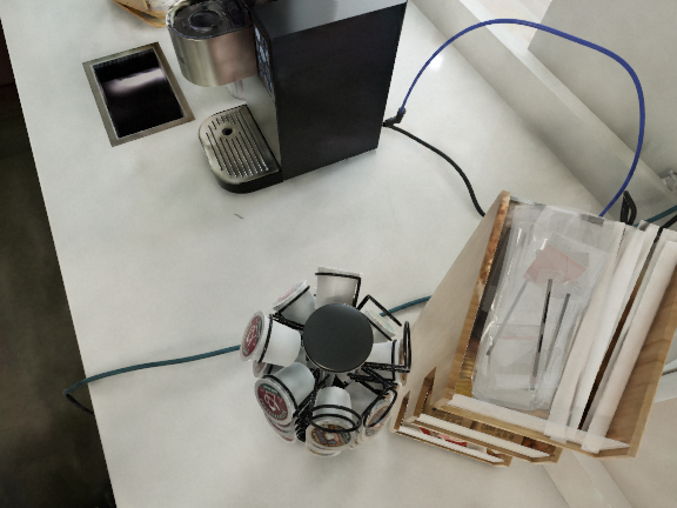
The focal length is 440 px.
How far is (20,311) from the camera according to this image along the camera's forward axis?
5.248 ft

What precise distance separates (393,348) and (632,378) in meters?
0.217

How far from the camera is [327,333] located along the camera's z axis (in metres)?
0.403

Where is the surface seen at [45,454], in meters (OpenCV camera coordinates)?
(-0.965, 0.659, 1.386)

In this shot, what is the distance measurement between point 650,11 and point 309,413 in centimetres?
82.9

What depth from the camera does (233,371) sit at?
2.339 feet

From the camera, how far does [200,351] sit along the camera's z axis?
0.724 meters

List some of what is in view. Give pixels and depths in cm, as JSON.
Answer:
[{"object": "black coffee pod rack", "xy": [323, 339], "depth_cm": 40.0}]

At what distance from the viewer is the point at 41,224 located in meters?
1.777

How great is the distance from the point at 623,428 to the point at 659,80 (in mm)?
640

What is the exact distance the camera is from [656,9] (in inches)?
28.71

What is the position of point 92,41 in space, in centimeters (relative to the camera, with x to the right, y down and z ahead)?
(-61.5, -53.0, 105.9)

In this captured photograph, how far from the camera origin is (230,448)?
0.659 m

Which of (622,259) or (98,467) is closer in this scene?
(622,259)

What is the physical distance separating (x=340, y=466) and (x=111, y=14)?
1.204 metres

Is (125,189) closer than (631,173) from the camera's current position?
No

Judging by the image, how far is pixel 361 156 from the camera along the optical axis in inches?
37.04

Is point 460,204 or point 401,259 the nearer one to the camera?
point 401,259
